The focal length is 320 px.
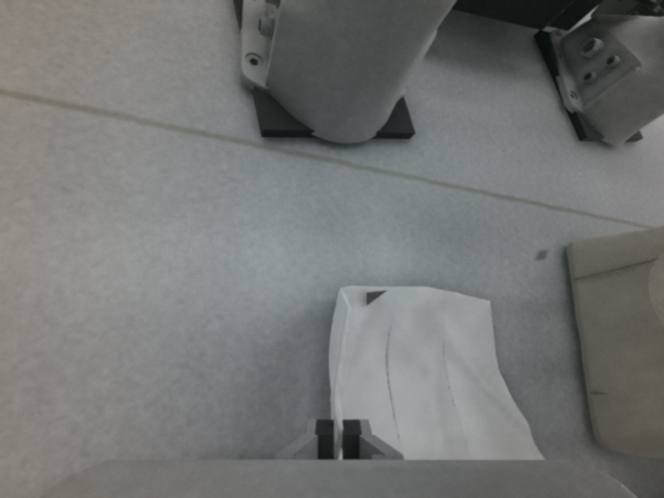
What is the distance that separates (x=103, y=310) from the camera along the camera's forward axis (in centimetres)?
21.4

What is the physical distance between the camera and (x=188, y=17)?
302mm

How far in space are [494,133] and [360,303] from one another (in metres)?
0.33

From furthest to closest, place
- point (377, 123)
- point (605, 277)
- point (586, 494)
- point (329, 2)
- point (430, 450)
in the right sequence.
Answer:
point (605, 277) → point (377, 123) → point (430, 450) → point (329, 2) → point (586, 494)

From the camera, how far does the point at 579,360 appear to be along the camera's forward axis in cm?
36.4

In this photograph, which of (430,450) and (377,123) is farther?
(377,123)

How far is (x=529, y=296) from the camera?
364 millimetres

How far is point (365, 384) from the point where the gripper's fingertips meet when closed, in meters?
0.09

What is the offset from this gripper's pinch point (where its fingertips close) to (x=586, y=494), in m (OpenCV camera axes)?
(0.081, -0.018, -0.069)

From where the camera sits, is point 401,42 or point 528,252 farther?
point 528,252

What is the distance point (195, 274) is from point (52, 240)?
0.306 feet

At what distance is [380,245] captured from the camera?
12.18 inches

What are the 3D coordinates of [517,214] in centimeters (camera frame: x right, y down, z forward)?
(23.2, -4.3, 39.5)

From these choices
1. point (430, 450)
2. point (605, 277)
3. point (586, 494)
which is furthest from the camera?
point (605, 277)

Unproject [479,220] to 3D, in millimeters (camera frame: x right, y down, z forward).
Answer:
(172, -33, 368)

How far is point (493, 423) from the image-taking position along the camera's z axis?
28.2cm

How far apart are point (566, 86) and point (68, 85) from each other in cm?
64.0

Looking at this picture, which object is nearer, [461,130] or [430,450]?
[430,450]

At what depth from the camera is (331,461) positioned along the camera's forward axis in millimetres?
122

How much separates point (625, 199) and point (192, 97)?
63.0 centimetres

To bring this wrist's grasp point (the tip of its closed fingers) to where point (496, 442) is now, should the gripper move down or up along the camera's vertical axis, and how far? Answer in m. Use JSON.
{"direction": "down", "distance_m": 0.067}

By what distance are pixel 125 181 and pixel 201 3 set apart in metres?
0.20

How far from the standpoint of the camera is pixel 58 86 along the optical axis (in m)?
0.24

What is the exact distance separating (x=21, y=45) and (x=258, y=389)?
317 millimetres

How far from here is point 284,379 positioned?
0.24 metres

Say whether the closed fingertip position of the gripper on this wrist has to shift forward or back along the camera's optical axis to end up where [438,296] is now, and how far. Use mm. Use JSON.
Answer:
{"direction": "forward", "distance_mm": 124}

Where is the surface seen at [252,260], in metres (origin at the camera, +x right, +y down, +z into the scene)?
(-0.065, 0.010, 0.260)
